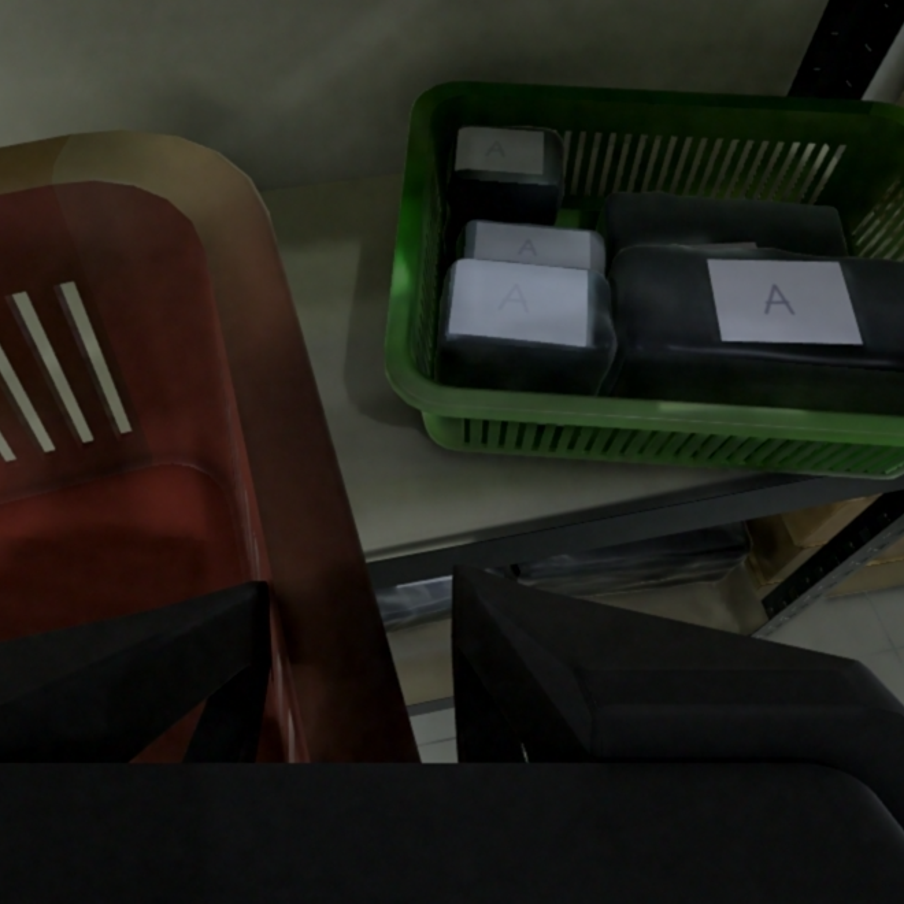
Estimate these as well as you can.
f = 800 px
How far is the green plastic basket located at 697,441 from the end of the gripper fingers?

about 14.1 in

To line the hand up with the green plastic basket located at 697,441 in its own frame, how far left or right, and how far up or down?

right by 6.6 in, down by 2.7 in

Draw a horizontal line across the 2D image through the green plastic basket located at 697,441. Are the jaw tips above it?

no

